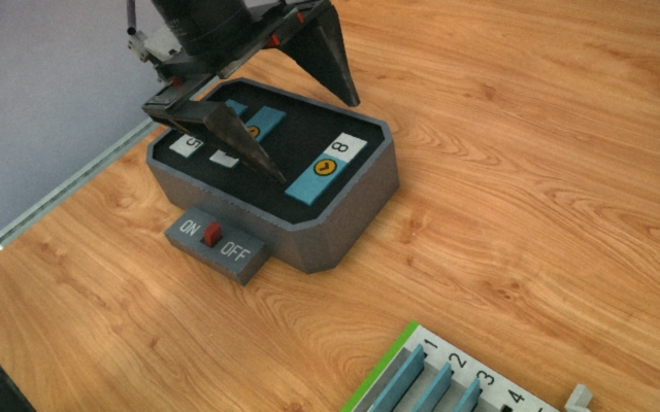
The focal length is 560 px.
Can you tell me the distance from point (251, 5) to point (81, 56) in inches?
9.79

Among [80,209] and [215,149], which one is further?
[80,209]

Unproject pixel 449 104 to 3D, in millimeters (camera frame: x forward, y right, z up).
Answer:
(545, 117, 100)

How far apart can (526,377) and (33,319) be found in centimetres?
39.1

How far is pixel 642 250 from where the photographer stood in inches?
15.72

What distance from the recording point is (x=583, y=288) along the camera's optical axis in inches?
15.31

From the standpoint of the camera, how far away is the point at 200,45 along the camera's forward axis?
0.394 m

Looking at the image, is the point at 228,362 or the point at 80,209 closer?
the point at 228,362

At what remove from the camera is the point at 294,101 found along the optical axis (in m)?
0.509

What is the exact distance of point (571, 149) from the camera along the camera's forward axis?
47.5 cm

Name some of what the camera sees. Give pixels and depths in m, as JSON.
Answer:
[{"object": "flat rectangular slab", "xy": [338, 153], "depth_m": 0.449}, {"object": "thin blue plate", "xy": [386, 405], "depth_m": 0.343}, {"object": "dark grey box", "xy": [303, 238], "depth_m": 0.408}]

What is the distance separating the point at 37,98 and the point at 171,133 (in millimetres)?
192

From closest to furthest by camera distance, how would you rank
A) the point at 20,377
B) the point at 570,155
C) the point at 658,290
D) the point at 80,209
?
the point at 658,290 < the point at 20,377 < the point at 570,155 < the point at 80,209

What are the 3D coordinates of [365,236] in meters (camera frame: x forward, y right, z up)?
(0.457, 0.029, -0.025)

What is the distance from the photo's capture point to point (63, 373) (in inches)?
16.76

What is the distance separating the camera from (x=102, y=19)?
2.012ft

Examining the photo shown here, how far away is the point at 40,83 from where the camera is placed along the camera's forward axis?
59.0cm

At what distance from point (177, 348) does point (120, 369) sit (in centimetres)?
4.5
